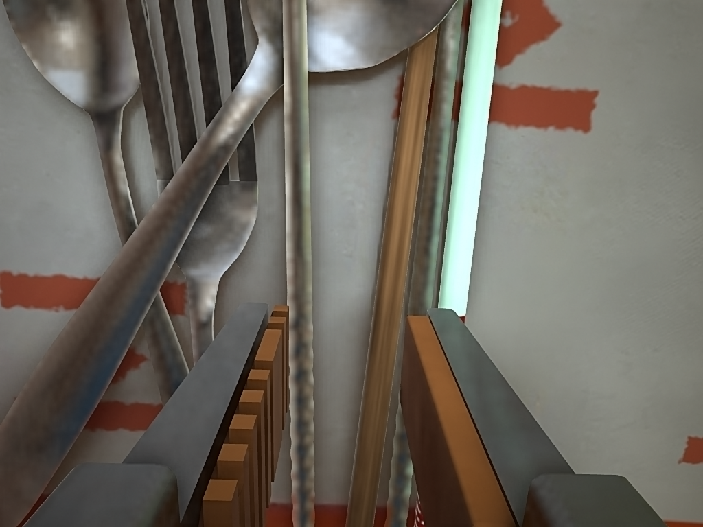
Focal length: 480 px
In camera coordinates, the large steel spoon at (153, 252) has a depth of 9.4 cm.
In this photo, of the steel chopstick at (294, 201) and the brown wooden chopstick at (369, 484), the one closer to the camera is the steel chopstick.
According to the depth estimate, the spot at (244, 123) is 8.8 cm from the camera.
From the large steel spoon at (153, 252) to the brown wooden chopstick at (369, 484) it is 7.5 cm.
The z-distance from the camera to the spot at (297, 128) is 8.9 cm.
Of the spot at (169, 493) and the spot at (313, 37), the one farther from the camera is the spot at (313, 37).
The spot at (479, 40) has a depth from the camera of 9.3 cm.
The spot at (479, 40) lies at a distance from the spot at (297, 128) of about 3.9 cm.
